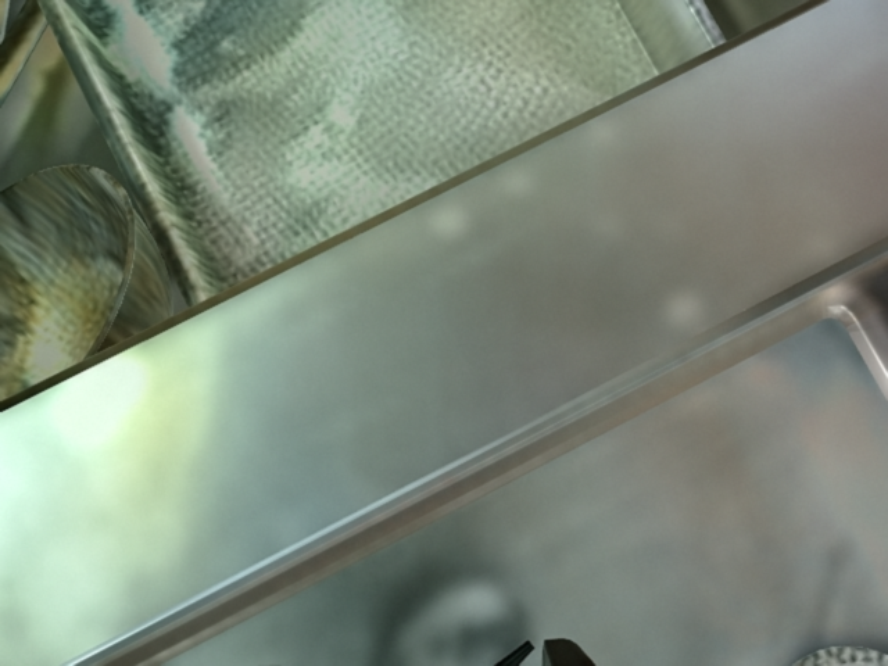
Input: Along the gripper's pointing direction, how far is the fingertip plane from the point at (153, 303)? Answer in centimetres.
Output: 24.2 centimeters
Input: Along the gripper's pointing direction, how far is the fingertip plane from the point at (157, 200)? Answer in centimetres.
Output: 27.8 centimeters
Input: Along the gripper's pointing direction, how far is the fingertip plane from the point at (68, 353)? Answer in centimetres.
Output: 29.2 centimeters
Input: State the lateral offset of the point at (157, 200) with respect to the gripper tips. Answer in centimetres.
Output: left: 9.1 centimeters
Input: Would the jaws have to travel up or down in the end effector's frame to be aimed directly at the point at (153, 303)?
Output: down
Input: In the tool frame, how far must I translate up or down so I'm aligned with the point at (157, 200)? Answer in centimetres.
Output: down: 3.2 centimeters
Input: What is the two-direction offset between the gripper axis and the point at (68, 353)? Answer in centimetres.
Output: left: 13.6 centimeters, then down: 9.7 centimeters
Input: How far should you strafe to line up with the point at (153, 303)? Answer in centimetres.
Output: left: 8.7 centimeters
